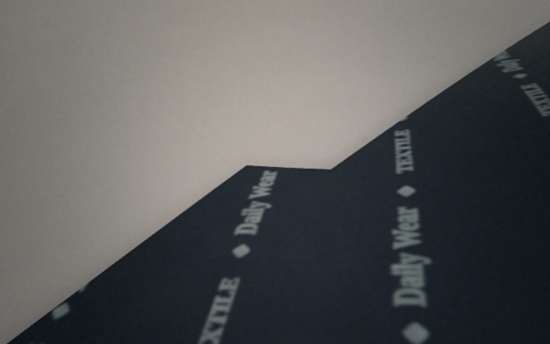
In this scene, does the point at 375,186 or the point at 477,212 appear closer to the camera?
the point at 477,212

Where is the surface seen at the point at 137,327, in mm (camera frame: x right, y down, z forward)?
(-38, 42, 114)

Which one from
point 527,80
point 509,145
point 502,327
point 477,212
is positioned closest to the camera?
point 502,327

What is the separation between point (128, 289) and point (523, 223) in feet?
0.374

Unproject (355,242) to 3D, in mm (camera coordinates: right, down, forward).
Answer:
(24, 21, 122)

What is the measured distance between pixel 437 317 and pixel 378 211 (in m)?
0.040

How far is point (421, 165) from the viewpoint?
143 mm

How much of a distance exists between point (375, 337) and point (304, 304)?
20mm

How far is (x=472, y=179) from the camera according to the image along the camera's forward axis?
13.0cm

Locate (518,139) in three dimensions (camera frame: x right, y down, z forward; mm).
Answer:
(82, -11, 140)

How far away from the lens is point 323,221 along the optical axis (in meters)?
0.132

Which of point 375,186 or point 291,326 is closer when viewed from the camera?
point 291,326

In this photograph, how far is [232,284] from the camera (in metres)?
0.119

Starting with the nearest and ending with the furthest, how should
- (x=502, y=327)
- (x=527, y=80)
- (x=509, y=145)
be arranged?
(x=502, y=327), (x=509, y=145), (x=527, y=80)

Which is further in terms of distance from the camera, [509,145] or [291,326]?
[509,145]

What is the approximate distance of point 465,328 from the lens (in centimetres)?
9.3

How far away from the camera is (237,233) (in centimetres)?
13.7

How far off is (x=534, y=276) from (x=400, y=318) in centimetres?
3.3

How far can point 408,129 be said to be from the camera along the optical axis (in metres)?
0.166

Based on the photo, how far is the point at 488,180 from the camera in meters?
0.128

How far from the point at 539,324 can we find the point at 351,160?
0.270 feet

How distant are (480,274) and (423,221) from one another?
2.3 centimetres

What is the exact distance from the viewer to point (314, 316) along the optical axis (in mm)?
105
